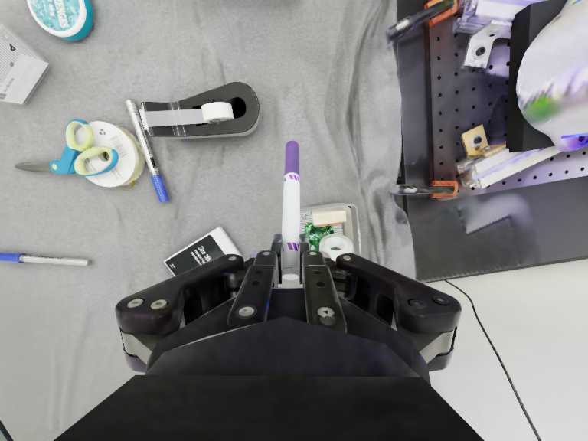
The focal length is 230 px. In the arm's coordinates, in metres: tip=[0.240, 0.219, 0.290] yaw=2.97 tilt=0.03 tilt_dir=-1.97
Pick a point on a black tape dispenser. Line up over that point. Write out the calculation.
Black tape dispenser: at (168, 115)
Where the gripper would land: (291, 200)
Offset right in the image: about -0.168 m
Offset up in the image: about 0.127 m
Image right, in the arm's axes = (cos(yaw), sin(yaw)) = (cos(2.97), sin(2.97)) = (-0.985, 0.171)
Image up, in the arm's axes = (-sin(yaw), cos(yaw)) = (-0.171, -0.985)
Move = offset right * image right + offset up * image up = -0.168 * (-0.985, 0.171) + 0.127 * (-0.171, -0.985) = (0.144, -0.154) m
Goal = tip + move = (0.240, 0.219) + (0.144, -0.154) = (0.384, 0.065) m
Length of the move = sqrt(0.144^2 + (-0.154)^2) = 0.211 m
Lined up already (within 0.02 m)? 0.211 >= 0.02, so no
